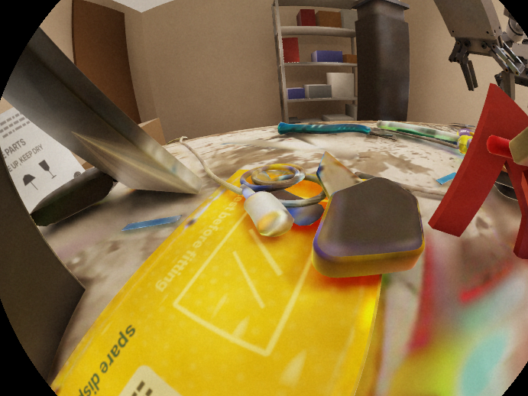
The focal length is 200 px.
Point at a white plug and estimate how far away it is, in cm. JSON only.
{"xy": [273, 219], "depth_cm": 7.0}
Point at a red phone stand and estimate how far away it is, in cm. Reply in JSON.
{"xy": [485, 165], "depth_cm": 5.9}
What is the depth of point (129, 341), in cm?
3.9
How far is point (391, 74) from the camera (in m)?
0.47
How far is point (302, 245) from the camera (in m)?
0.07
